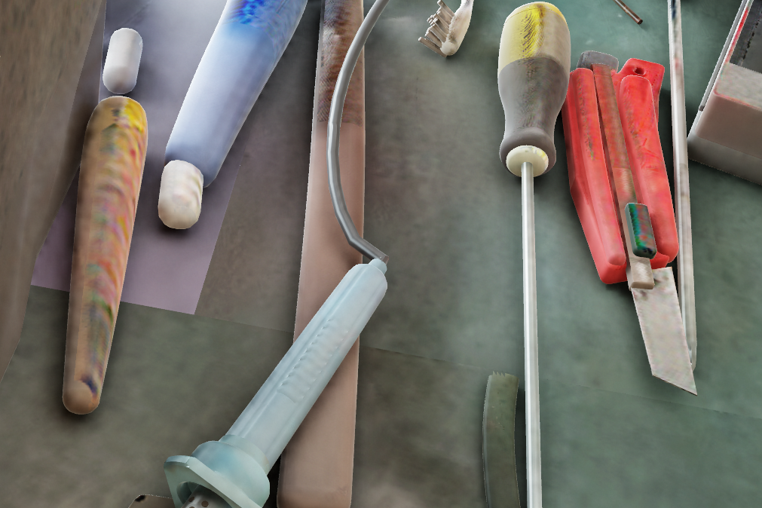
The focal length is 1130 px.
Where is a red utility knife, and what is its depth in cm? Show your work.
Location: (630, 243)
Edge pixels: (583, 229), (675, 220)
Apparent size = sqrt((675 - 583)^2 + (229 - 220)^2) = 92 px
True size: about 3.6 cm
Distance = focal length * true size / apparent size = 1130 * 3.6 / 92 = 44.2 cm
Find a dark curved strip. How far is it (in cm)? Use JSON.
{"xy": [503, 482], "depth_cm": 37.8}
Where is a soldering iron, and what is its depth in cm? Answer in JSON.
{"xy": [218, 494], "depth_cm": 33.4}
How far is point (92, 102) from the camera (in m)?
0.47
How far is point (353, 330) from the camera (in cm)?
38.7
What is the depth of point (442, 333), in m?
0.43
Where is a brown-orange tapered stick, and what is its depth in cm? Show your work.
Location: (97, 272)
Edge pixels: (73, 251), (127, 259)
Apparent size = sqrt((127 - 73)^2 + (259 - 251)^2) = 55 px
True size: about 2.1 cm
Distance = focal length * true size / apparent size = 1130 * 2.1 / 55 = 43.1 cm
